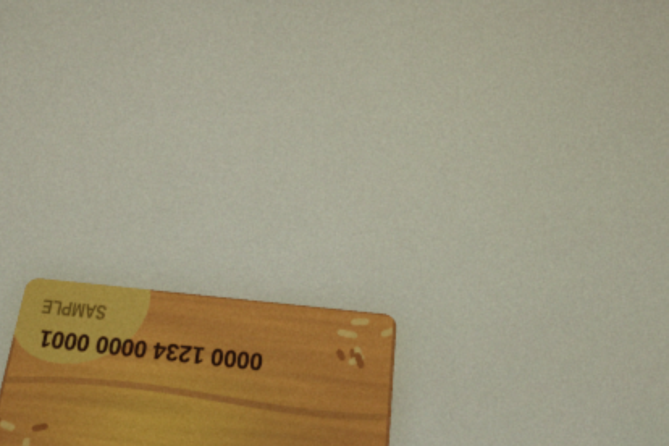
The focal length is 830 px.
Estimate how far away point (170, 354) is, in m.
0.188
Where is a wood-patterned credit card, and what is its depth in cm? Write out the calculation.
Pixel: (122, 409)
Edges: (0, 392), (389, 438)
Apparent size = √((389 − 0)² + (438 − 392)²) = 392 px
Actual size ≈ 8.7 cm
Distance = focal length × actual size / apparent size = 830 × 8.7 / 392 = 18.4 cm
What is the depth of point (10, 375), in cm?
18.7
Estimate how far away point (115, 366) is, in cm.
18.7
